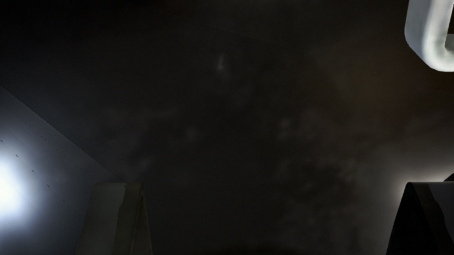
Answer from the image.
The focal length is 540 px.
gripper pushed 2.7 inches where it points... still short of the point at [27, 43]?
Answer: yes
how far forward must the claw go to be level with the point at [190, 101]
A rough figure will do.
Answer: The approach depth from the fingertips to the point at [190, 101] is about 6 inches.
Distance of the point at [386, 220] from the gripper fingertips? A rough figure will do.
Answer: From the end effector fingertips to the point at [386, 220] it is 10 inches.
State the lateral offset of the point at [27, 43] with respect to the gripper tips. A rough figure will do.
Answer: Compared with the fingertips, the point at [27, 43] sits off to the side by 4 inches to the left.
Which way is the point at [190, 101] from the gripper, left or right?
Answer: The side of the gripper that the point at [190, 101] is on is the left.
